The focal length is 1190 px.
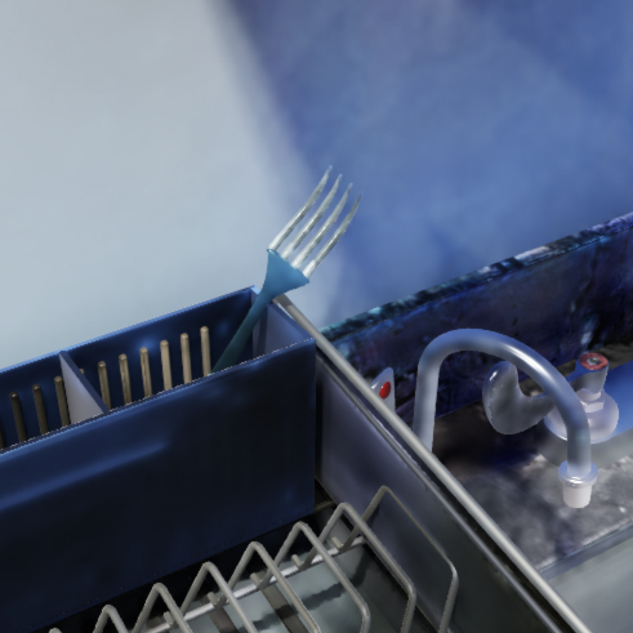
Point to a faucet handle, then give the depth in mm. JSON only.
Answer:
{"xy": [498, 402], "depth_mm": 634}

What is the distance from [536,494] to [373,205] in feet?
0.670

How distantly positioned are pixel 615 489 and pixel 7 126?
0.414m

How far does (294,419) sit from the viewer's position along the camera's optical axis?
0.554 meters

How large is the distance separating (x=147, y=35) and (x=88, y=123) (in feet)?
0.150

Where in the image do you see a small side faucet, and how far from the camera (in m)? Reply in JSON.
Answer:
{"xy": [540, 370], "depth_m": 0.548}

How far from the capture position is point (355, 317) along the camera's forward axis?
678 millimetres

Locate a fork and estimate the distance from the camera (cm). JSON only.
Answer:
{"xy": [276, 285], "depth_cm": 55.6}

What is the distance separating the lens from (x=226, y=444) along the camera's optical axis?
53.9 cm

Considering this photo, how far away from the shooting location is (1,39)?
1.574ft

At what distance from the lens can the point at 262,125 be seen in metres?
0.572

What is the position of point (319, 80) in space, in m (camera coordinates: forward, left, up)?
(0.575, -0.001, 0.113)

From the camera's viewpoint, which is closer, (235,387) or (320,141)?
(235,387)

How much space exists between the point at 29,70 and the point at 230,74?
0.096 m

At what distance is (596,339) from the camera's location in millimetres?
800

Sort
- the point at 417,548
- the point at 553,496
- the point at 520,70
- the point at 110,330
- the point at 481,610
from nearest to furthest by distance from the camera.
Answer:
the point at 481,610, the point at 417,548, the point at 110,330, the point at 520,70, the point at 553,496

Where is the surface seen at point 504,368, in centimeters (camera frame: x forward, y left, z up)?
(62.5, -9.9, -2.7)

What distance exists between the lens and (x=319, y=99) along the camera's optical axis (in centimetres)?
58.2

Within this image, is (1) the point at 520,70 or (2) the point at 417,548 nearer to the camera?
(2) the point at 417,548

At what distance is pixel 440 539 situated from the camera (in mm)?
507
